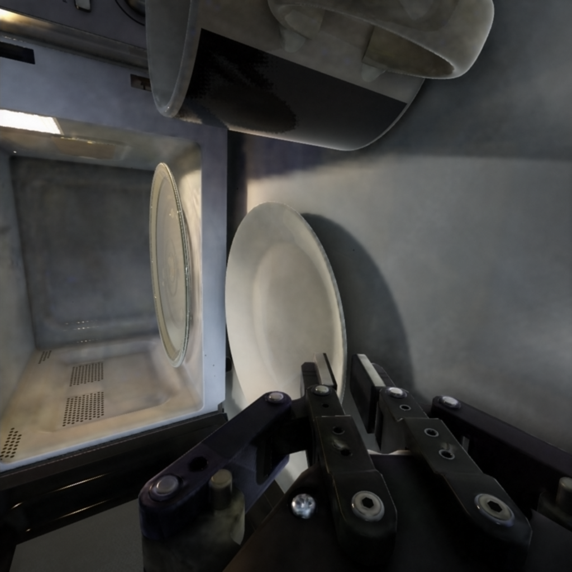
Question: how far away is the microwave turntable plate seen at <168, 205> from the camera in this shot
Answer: 39.1 centimeters, roughly.

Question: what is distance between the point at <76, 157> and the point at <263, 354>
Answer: 37.1 centimeters

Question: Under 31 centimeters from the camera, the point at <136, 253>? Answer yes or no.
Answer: No

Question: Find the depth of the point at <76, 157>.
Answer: The camera is 40.7 centimeters from the point at <76, 157>.

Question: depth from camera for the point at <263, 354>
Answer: 29.0 centimeters or so.

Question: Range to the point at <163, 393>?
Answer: The depth is 38.8 centimeters.

